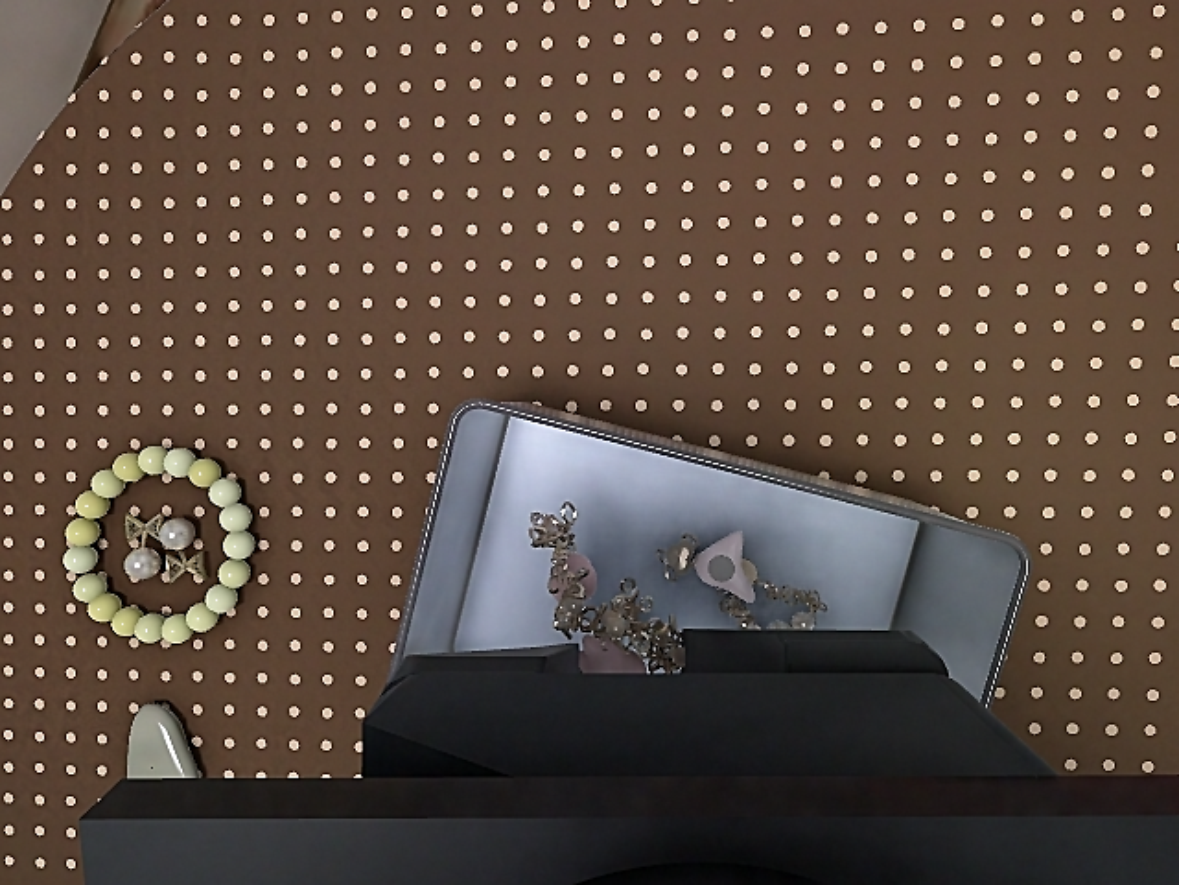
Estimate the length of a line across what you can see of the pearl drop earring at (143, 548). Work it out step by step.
Physical size ≈ 1.9 cm
Opposite edges: (143, 523), (143, 578)
Size in pixels = 578 − 523 = 55 px
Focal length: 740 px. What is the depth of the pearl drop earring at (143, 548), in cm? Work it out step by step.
Distance from the camera = focal length × physical size / size in pixels = 740 × 1.9 / 55 = 25.6 cm
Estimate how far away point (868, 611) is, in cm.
25.1
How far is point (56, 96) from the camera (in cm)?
88.7
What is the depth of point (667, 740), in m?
0.079
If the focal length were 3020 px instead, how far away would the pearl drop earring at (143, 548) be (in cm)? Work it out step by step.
Distance from the camera = focal length × physical size / size in pixels = 3020 × 1.9 / 55 = 104.3 cm
